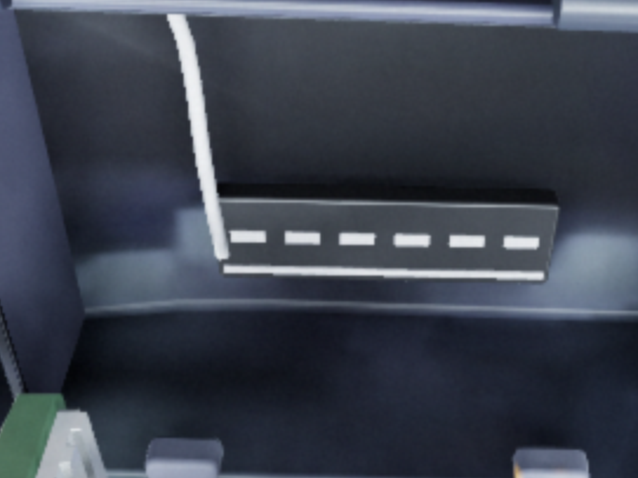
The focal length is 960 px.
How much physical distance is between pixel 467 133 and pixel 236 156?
33 millimetres

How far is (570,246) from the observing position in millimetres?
146

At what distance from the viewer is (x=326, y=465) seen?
13.7 centimetres

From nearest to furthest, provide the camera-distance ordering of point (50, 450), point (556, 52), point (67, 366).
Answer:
point (50, 450) < point (556, 52) < point (67, 366)

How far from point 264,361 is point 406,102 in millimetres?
47

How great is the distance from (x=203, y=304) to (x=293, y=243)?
2.4 centimetres

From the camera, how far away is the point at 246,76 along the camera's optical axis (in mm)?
129

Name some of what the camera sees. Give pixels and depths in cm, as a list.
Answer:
- thin black strip [281, 215]: 13.8 cm

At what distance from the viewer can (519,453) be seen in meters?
0.134

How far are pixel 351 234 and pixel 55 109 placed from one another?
45 millimetres

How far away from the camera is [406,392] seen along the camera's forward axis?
145 millimetres

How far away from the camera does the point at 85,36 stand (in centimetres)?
12.5

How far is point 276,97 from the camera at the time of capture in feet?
0.429

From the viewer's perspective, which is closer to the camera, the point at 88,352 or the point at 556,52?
the point at 556,52

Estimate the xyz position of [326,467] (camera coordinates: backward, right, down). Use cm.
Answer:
(-13.6, 0.1, 3.2)

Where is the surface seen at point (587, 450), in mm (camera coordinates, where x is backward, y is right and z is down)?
(-137, 39, 30)

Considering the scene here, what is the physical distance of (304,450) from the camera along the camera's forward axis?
0.138 meters

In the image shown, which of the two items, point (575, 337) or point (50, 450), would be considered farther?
point (575, 337)
